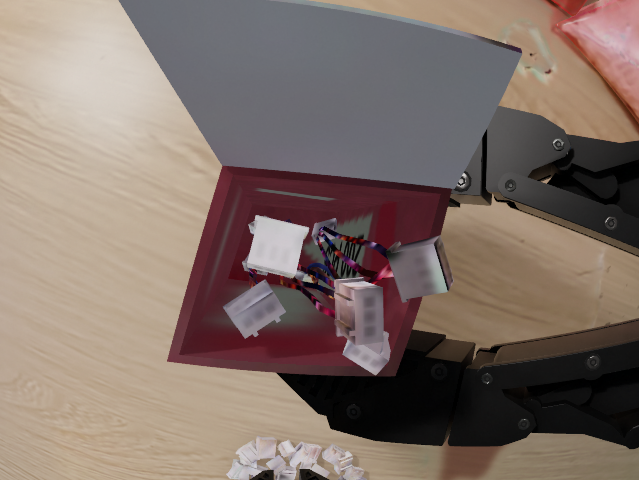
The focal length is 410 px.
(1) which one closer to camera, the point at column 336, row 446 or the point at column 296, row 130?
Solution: the point at column 296, row 130
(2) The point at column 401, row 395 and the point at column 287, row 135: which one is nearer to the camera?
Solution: the point at column 287, row 135
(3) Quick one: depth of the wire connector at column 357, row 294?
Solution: around 65 millimeters
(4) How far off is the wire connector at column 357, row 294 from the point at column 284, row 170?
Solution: around 26 millimeters
